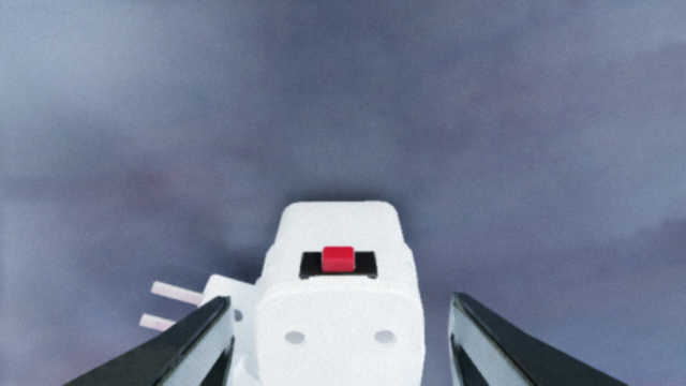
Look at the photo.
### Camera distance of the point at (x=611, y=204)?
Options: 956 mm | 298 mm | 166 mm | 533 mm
166 mm

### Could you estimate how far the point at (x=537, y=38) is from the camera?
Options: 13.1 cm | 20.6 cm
13.1 cm

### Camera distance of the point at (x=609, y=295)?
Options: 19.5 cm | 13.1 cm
19.5 cm

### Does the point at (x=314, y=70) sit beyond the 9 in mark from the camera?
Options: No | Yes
No

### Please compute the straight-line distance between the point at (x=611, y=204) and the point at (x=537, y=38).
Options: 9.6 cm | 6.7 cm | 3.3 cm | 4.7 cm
6.7 cm

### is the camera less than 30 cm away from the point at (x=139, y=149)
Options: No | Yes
Yes

